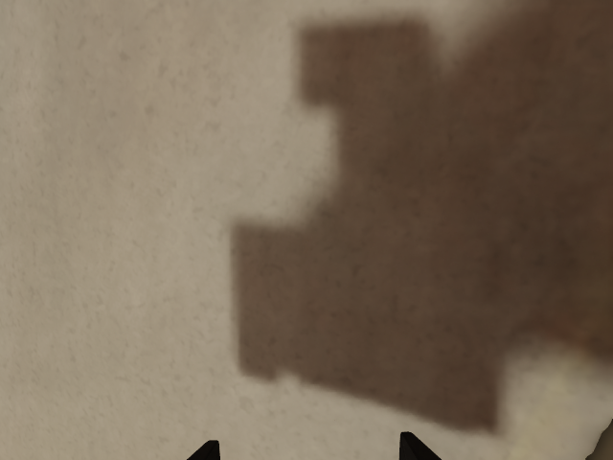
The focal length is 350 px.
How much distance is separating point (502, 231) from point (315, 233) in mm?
66

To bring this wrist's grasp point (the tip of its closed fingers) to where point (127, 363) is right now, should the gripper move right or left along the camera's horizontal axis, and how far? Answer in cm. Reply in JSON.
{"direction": "left", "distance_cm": 9.9}

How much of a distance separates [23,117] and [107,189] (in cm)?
6.4

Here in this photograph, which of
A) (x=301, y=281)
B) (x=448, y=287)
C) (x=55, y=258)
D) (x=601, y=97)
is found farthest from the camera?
(x=55, y=258)

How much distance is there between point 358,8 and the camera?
0.395 ft

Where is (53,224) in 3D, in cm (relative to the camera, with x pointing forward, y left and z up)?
(19.1, 13.8, 0.3)

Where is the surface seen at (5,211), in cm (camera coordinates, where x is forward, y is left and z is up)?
(20.3, 17.4, 1.1)

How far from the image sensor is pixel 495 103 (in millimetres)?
111

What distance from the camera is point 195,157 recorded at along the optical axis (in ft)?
0.502

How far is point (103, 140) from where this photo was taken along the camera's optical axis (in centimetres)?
16.8

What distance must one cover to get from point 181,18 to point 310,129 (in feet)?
0.235

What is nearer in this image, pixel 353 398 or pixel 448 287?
pixel 448 287

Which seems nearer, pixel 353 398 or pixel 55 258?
pixel 353 398

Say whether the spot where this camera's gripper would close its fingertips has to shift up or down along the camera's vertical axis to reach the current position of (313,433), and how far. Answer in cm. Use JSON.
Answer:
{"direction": "down", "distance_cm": 2.9}

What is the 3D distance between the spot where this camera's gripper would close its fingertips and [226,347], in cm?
8.0

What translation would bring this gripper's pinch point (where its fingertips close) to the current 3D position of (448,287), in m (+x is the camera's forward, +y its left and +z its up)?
(0.027, -0.050, 0.043)

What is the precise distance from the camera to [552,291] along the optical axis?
112 millimetres

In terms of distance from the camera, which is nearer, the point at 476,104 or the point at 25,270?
the point at 476,104

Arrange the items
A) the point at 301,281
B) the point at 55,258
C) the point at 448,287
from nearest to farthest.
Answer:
the point at 448,287 < the point at 301,281 < the point at 55,258

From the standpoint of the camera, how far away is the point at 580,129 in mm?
103

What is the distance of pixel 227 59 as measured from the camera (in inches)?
5.49

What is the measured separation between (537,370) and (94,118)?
211 mm

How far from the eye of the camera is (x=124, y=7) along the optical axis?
0.151 m

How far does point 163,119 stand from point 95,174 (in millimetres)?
51

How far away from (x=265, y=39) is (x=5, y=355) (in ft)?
0.843

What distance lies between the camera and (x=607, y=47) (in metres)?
0.098

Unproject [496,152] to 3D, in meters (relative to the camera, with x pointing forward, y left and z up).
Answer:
(0.113, -0.061, 0.025)
